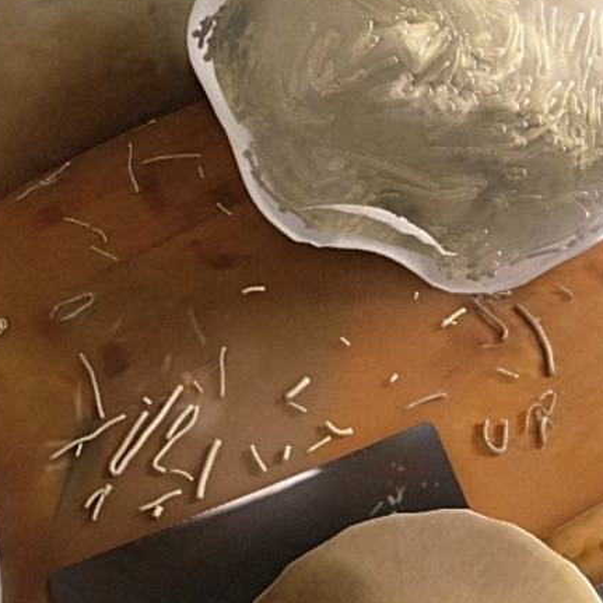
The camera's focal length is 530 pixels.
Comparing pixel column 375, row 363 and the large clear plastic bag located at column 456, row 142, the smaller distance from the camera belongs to the large clear plastic bag located at column 456, row 142.
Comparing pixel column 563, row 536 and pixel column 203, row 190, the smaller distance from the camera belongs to pixel column 563, row 536.
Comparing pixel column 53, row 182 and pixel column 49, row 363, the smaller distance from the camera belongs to pixel column 49, row 363.
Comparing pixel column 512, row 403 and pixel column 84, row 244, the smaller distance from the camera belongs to pixel column 512, row 403.
